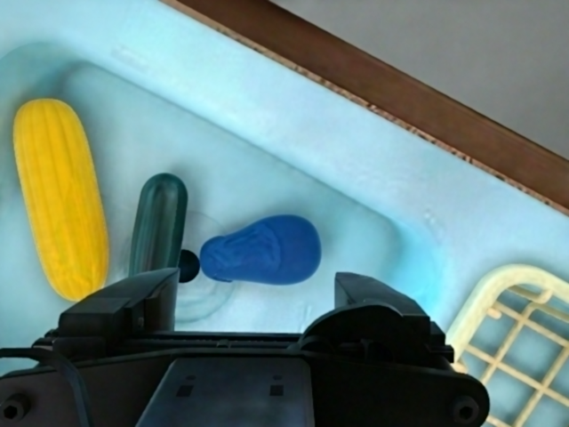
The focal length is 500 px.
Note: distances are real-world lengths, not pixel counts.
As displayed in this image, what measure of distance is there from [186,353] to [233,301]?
0.160 m

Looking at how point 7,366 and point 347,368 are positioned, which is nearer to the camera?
point 347,368

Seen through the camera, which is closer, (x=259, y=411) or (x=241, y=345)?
(x=259, y=411)

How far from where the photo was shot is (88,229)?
0.775 ft

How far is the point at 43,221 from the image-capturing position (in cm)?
22.9

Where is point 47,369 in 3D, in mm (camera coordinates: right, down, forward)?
(-48, 32, 102)

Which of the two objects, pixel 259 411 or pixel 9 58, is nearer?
pixel 259 411

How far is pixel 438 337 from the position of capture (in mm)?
122

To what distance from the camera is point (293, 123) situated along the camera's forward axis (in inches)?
7.77

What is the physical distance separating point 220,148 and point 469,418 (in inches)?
7.21

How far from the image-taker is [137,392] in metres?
0.102

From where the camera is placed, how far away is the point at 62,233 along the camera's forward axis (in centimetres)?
23.0

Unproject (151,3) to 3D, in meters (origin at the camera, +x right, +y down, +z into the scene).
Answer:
(-0.051, -0.081, 0.195)

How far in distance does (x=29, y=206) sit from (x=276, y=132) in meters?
0.122

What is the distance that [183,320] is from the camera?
0.862 ft

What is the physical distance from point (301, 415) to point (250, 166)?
0.185 m

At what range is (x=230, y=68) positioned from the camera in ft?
0.643
